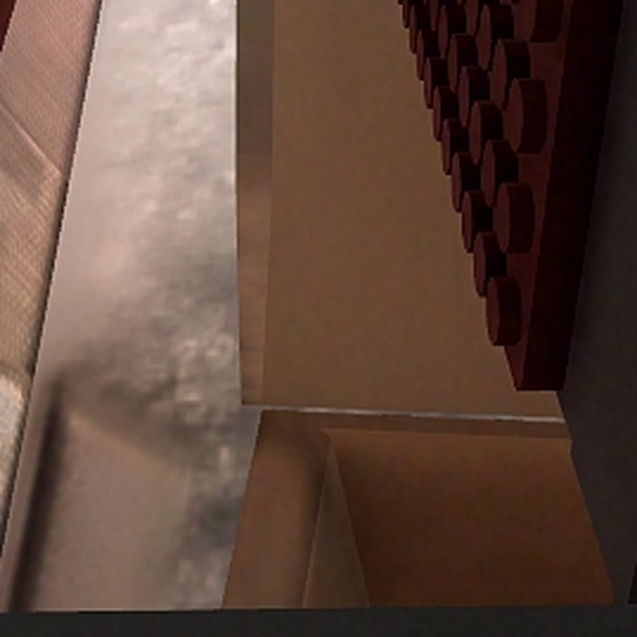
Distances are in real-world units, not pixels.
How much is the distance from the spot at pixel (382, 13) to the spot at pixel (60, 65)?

About 157 millimeters.

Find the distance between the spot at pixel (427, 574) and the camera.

About 176 millimeters.

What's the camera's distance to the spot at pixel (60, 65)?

About 294 millimeters.

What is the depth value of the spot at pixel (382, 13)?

About 150 millimeters.

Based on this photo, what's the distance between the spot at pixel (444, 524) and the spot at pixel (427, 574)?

About 13 millimeters.

